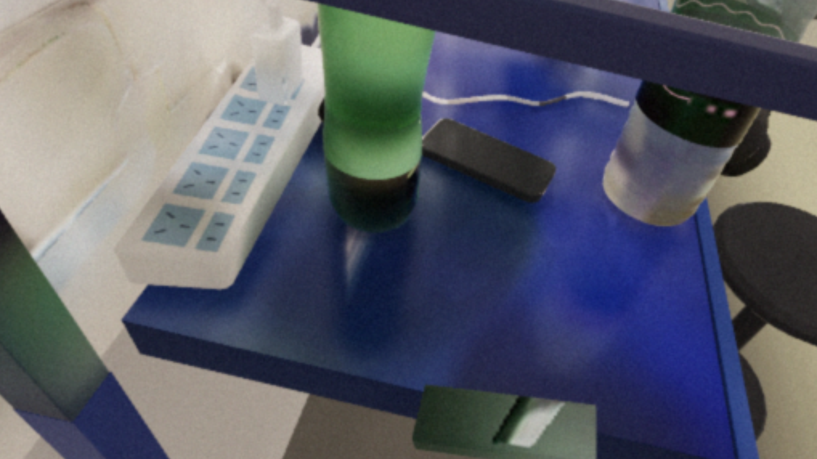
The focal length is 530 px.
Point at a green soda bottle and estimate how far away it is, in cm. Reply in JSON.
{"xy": [365, 98], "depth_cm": 28.5}
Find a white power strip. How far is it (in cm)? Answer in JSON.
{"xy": [236, 151], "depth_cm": 36.4}
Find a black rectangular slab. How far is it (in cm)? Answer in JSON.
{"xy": [536, 172], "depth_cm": 43.6}
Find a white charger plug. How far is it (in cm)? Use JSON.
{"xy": [278, 85], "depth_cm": 38.9}
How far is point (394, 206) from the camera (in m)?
0.35
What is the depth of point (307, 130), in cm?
41.5
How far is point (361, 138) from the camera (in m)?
0.30
